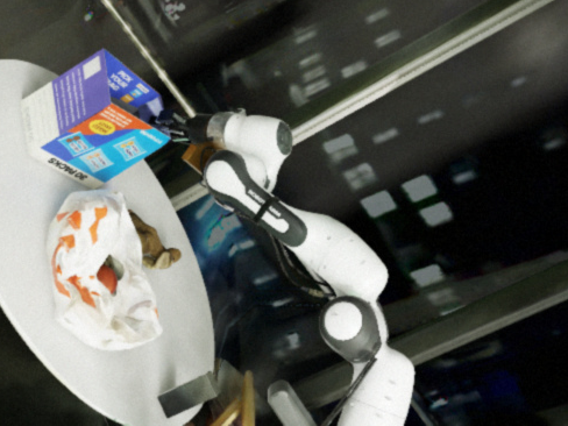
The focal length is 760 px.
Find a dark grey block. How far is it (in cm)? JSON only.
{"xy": [185, 393], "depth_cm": 156.7}
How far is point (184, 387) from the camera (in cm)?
156.8
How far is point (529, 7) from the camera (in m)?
2.974
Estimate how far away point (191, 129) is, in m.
1.679
